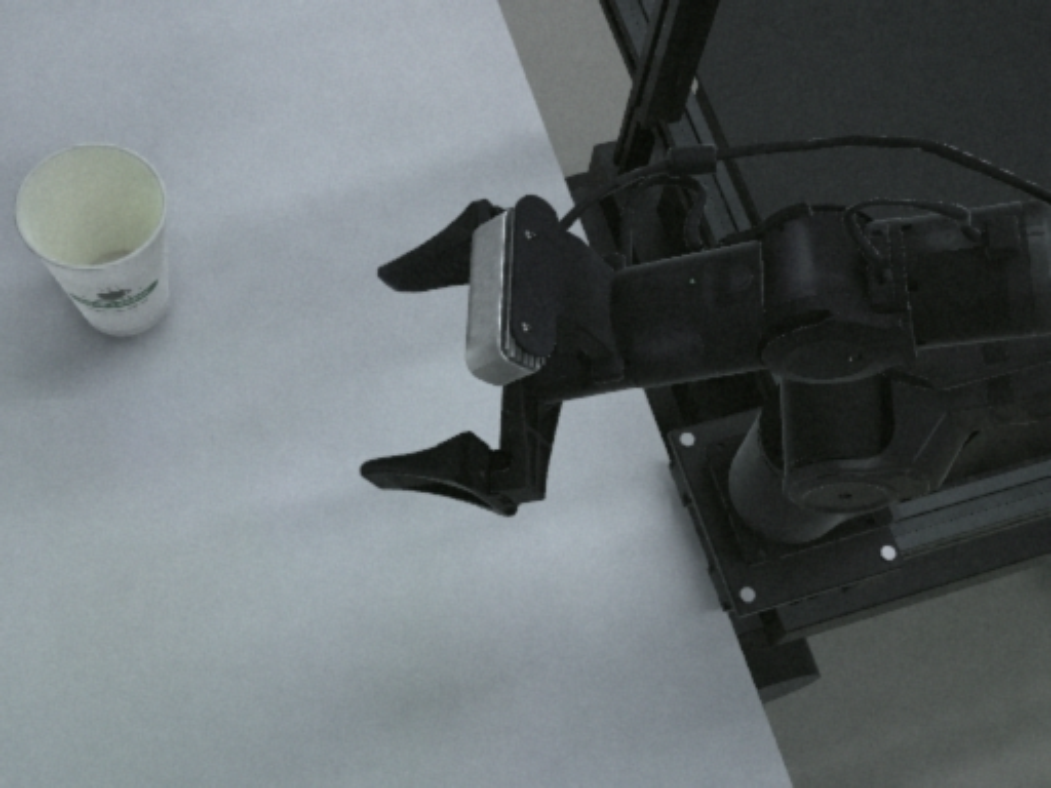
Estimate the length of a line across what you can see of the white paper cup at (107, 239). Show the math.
Physical size ≈ 8.0 cm
Opposite edges: (23, 239), (166, 239)
Size in the image = 166 − 23 = 143 px
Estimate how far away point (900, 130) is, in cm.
102.8
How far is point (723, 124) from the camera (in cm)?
101.6
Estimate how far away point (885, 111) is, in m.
1.03
